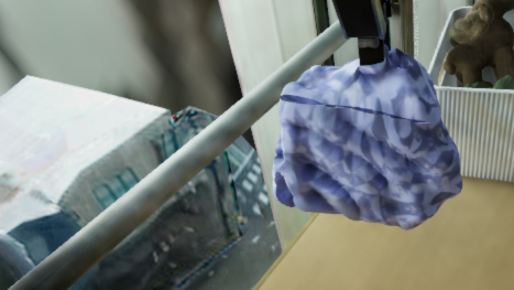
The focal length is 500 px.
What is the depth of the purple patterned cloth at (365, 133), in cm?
45.7
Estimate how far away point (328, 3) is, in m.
1.03
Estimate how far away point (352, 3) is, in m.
0.36
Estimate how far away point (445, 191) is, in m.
0.45
